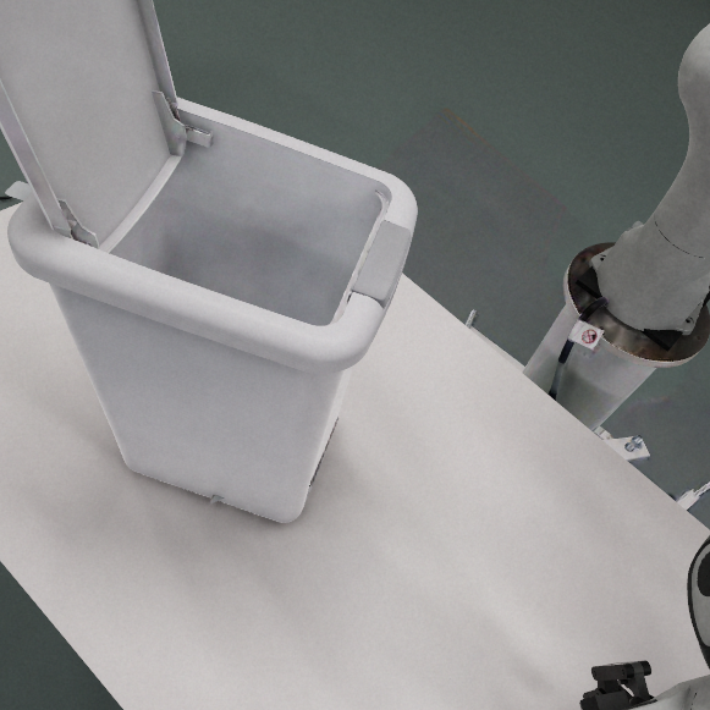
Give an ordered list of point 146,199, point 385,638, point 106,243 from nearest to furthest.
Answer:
point 106,243, point 146,199, point 385,638

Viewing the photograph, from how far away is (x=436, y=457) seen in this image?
0.763 meters

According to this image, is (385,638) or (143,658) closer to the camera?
(143,658)

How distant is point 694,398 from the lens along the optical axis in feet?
6.138

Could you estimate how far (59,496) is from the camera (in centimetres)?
67.2

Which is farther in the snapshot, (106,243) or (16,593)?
(16,593)

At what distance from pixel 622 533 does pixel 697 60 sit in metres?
0.539

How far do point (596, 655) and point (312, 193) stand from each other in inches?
21.57

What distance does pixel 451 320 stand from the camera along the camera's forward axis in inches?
35.24

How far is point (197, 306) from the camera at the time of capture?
417 millimetres

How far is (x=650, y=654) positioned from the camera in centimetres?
65.6

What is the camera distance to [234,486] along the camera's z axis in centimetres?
64.5

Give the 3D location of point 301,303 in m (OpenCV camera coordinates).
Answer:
(-0.052, -0.049, 0.656)

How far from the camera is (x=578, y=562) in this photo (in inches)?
27.86

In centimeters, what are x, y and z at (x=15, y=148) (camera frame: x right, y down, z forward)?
(-18.9, -11.4, 38.6)

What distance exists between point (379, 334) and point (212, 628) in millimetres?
419

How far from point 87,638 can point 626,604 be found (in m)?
0.561
